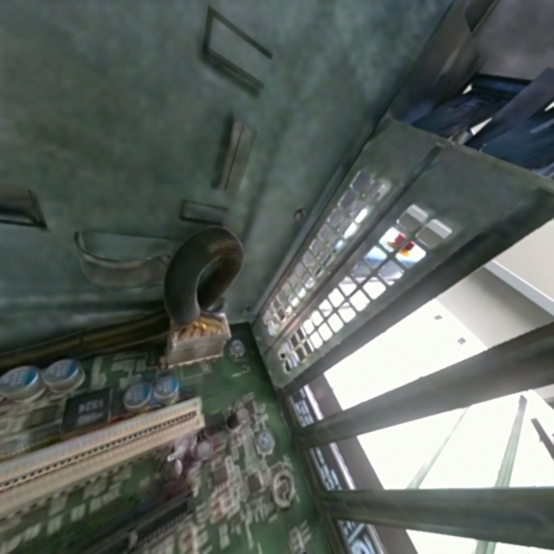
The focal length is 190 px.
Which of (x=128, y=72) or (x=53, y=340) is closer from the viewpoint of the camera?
(x=128, y=72)

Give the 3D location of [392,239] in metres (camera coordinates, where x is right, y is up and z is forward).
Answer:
(0.206, 0.067, 0.342)

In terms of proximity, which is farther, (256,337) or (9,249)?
(256,337)

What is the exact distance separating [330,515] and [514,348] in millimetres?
87

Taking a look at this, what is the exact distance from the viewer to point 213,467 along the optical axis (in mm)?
69

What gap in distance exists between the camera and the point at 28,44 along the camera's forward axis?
0.030 meters

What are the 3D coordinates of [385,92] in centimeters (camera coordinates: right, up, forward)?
(3.1, 5.2, 5.4)

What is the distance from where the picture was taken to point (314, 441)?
0.078 meters

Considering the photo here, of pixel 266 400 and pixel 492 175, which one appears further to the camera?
pixel 266 400

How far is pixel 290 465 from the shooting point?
0.259 feet

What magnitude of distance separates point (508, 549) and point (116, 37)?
0.269 meters

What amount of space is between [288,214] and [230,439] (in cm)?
9.1

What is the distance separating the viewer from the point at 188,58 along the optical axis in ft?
0.120

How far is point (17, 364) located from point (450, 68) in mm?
158

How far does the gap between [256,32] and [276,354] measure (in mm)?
106

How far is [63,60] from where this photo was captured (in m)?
0.032

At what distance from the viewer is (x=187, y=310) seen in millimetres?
55

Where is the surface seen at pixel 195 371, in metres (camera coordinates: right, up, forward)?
(-0.037, -0.043, 0.088)

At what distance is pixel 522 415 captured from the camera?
215mm

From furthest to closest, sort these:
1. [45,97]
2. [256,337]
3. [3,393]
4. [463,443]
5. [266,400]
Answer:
[463,443] > [256,337] > [266,400] > [3,393] > [45,97]

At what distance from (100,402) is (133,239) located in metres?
0.056

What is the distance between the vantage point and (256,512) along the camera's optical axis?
0.218 feet

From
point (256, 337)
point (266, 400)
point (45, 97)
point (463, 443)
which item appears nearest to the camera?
point (45, 97)
